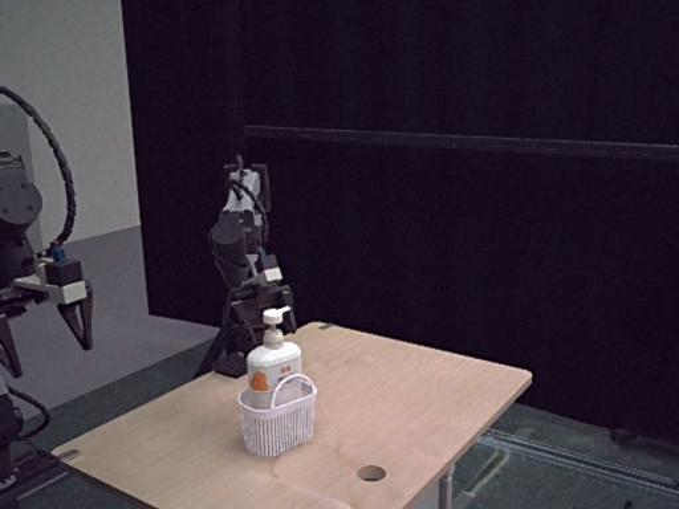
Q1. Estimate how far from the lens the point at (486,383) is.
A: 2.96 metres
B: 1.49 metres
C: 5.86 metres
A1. B: 1.49 metres

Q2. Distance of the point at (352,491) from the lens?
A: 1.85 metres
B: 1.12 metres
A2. B: 1.12 metres

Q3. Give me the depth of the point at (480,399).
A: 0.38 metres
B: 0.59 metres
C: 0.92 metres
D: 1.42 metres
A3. D: 1.42 metres

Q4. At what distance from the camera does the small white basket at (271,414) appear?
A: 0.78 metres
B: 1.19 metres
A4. B: 1.19 metres

